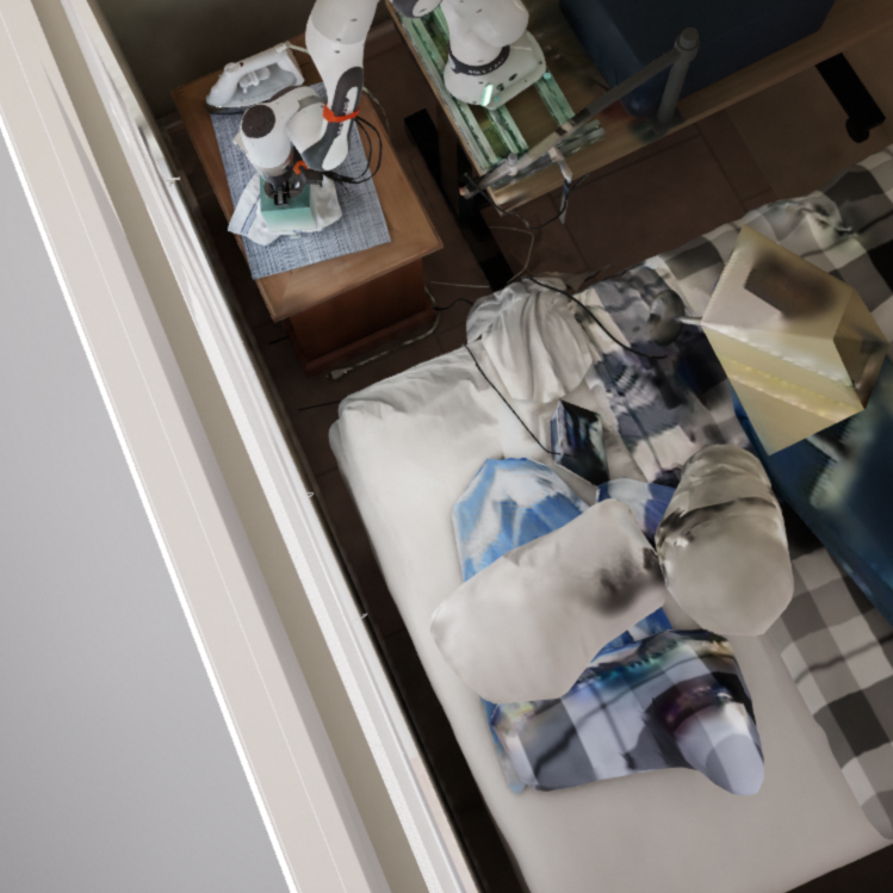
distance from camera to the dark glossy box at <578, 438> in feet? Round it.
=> about 9 feet
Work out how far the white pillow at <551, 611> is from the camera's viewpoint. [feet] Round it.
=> about 8 feet
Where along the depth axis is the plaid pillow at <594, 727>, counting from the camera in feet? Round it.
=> about 8 feet
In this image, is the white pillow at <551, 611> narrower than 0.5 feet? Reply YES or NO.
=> NO
